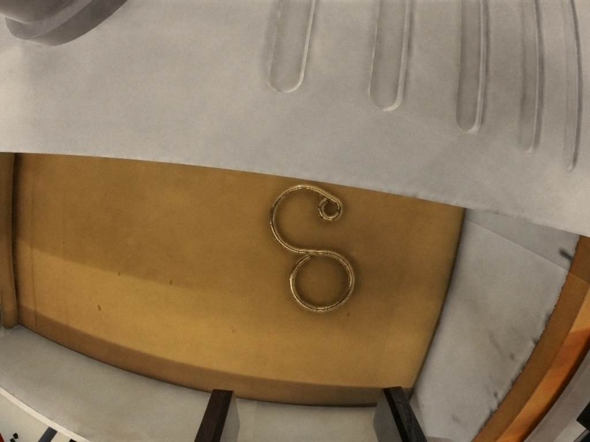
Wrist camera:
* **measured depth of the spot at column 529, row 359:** 3 inches
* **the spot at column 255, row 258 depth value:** 6 inches
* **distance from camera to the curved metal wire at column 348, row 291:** 6 inches
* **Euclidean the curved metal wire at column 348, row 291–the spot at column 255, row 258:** 2 inches
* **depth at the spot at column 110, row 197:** 6 inches
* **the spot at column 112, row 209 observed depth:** 6 inches
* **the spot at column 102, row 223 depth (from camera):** 6 inches
